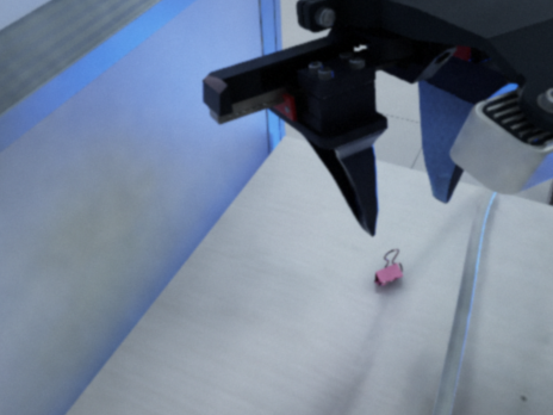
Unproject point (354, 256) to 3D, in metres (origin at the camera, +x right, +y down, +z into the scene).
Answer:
(0.048, 0.031, 0.345)

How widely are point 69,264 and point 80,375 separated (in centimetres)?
6.7

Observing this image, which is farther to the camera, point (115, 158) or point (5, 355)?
point (115, 158)

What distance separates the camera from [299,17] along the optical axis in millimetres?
213

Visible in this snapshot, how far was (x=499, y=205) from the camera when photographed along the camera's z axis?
1.222ft

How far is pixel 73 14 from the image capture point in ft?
0.770

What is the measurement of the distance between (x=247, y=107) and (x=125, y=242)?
121mm

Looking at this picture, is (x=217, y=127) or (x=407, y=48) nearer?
(x=407, y=48)

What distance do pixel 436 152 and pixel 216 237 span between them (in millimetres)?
153

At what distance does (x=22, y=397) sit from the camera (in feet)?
0.829

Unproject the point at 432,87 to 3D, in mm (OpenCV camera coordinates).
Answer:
(74, -57, 269)

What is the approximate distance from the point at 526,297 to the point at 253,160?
0.210 metres

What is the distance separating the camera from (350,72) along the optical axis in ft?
0.661

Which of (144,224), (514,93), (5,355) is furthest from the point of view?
(144,224)

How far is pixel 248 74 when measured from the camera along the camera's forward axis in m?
0.205

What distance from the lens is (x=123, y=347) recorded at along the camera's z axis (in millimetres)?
304

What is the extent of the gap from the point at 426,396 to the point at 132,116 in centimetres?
19.9

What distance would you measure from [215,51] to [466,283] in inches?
7.42

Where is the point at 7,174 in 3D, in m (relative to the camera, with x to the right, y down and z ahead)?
(-0.099, -0.012, 0.215)

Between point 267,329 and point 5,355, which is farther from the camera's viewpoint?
point 267,329

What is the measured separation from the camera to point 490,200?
34.4 cm

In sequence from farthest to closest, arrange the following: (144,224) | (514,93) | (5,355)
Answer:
(144,224)
(5,355)
(514,93)

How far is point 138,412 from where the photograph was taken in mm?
276
